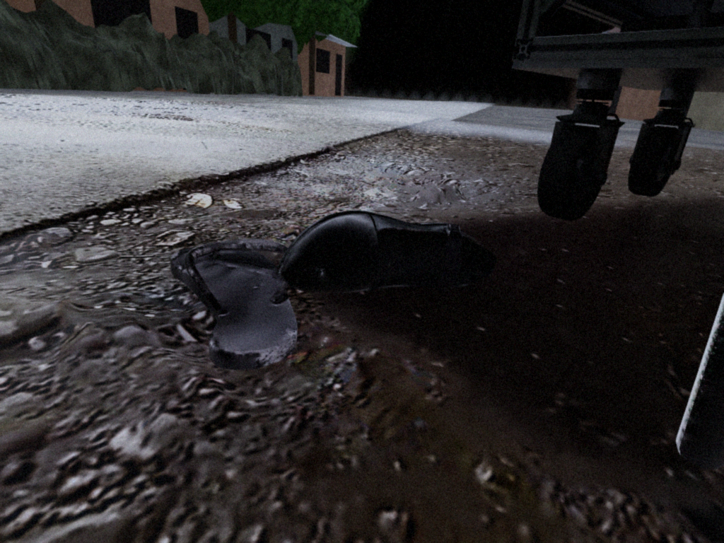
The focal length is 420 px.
The black shoe at (435, 261) closer than 1000 millimeters to the lens? Reply YES or NO. Answer: YES
Which is farther away in this picture, the spot at pixel (645, 80) or the dark grey flip flop at (242, 316)? Answer: spot at pixel (645, 80)
Estimate the true distance between the black shoe at (435, 261) and the spot at pixel (673, 85). In millimetres, please. Digits only. Answer: 646
Say the depth of the spot at pixel (673, 85). In millimetres, please. Digits only. Answer: 759
distance from the dark grey flip flop at (242, 316) to the spot at pixel (710, 344), in millimetres? Digits only. Answer: 307
What distance is the spot at pixel (710, 344) from the camera at, in millimetres? Digits only. Answer: 212
is the spot at pixel (580, 70) further away than 300 millimeters from cam
Reply YES or NO. Answer: YES
